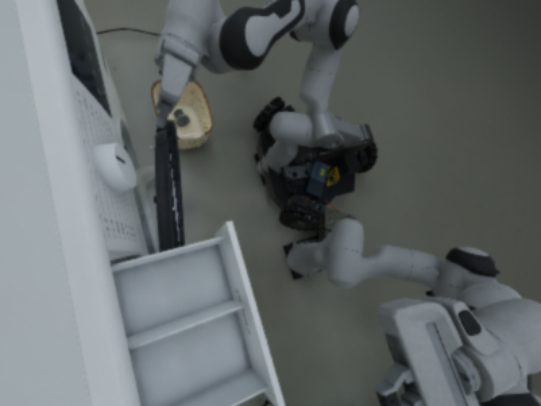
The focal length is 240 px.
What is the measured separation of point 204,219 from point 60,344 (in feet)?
3.059

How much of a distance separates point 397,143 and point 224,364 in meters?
1.795

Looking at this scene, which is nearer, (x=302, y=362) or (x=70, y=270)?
(x=70, y=270)

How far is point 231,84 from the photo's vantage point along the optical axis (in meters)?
1.364

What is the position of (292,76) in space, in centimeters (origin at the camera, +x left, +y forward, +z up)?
(-11.1, 155.3, 76.2)

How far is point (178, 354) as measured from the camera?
0.254 metres

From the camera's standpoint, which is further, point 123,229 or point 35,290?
point 123,229

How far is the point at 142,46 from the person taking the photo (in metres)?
1.224

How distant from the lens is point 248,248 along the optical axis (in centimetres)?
111.5

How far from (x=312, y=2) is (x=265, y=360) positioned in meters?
0.797

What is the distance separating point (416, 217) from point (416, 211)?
45mm

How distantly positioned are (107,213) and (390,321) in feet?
1.204

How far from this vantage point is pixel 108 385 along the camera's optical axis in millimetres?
161

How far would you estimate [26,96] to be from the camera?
0.657ft

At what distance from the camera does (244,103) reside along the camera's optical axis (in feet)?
4.464

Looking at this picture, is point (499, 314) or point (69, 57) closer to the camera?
point (69, 57)

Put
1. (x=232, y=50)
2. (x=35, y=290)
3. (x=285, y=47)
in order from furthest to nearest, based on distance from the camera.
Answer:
(x=285, y=47)
(x=232, y=50)
(x=35, y=290)

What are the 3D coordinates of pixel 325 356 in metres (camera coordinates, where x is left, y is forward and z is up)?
(-0.254, 1.099, -0.742)

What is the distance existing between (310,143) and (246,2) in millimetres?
1237

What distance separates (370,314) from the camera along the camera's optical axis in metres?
1.260

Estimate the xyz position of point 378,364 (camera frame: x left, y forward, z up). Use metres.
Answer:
(-0.532, 1.191, -0.826)

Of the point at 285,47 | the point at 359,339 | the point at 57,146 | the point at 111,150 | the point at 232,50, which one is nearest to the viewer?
the point at 57,146

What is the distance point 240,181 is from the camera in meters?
1.207
